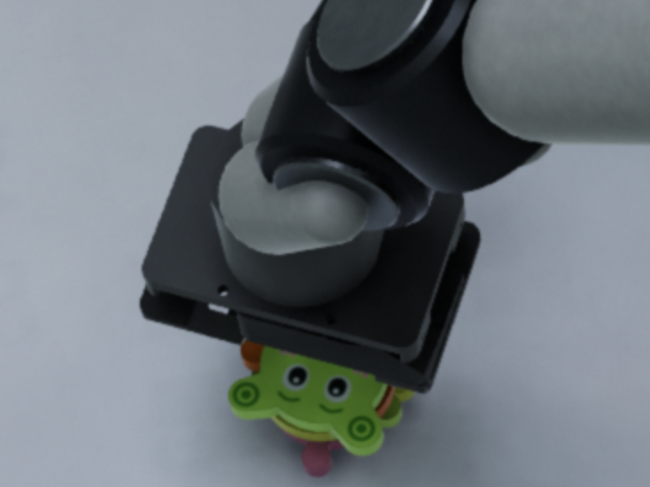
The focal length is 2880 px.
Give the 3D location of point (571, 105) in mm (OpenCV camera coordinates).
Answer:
(68, -38, 804)

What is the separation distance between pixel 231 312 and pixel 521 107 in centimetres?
30.5

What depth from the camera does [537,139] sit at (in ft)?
2.731

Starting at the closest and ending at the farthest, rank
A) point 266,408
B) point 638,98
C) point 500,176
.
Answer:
point 638,98
point 500,176
point 266,408

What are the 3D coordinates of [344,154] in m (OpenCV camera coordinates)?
(0.006, -0.027, 0.892)

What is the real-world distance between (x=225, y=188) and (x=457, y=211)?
100 mm

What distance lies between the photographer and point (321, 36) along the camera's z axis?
862 mm

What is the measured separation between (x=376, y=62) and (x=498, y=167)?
0.052 metres

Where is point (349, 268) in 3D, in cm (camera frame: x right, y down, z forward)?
(0.9, 0.9, 99.2)

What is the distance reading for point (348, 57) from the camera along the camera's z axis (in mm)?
847

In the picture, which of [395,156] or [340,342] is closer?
[395,156]

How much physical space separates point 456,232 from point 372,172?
0.417ft

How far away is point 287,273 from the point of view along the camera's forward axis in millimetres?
982

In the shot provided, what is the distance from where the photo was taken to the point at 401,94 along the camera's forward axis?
836 mm

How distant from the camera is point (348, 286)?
100.2 cm

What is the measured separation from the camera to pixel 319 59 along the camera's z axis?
2.832 feet

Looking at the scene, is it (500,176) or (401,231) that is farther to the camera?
(401,231)

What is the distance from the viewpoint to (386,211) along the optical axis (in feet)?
2.982

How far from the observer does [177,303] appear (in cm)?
104.2

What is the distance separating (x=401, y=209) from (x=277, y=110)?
0.165 ft

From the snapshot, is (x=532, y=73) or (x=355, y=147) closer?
(x=532, y=73)

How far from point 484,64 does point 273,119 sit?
0.348ft

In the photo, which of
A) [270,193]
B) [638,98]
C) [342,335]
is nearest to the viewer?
[638,98]
